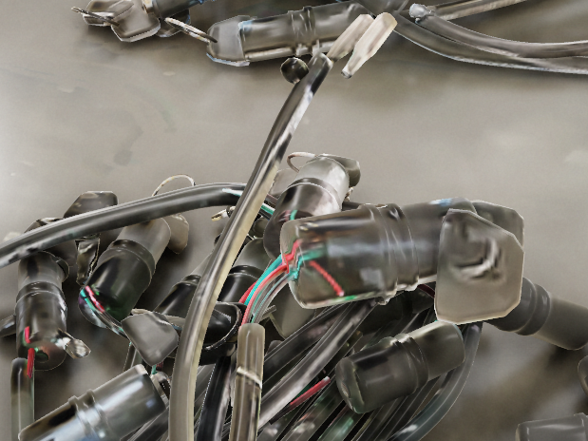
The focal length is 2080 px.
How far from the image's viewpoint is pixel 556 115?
0.98 meters

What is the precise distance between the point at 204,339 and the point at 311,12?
284 mm

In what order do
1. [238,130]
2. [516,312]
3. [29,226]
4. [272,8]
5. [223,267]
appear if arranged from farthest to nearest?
[272,8] > [238,130] > [29,226] > [516,312] > [223,267]

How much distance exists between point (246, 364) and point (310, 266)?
0.162 feet

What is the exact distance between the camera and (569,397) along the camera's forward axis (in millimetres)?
847

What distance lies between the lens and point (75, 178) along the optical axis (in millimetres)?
946

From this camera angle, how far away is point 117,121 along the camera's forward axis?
97.7 centimetres

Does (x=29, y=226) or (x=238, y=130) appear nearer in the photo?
(x=29, y=226)

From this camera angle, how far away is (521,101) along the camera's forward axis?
99.0 centimetres

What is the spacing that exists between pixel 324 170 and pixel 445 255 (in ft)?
0.31

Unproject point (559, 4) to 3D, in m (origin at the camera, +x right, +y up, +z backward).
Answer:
(0.134, 0.109, -1.048)

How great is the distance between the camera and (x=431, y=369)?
0.80 meters

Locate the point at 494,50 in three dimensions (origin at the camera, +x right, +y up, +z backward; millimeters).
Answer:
(96, 82, -1001)

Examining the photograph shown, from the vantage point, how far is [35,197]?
936 millimetres

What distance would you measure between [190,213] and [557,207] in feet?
0.54

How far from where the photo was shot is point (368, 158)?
3.143 ft

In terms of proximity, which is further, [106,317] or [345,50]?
[106,317]
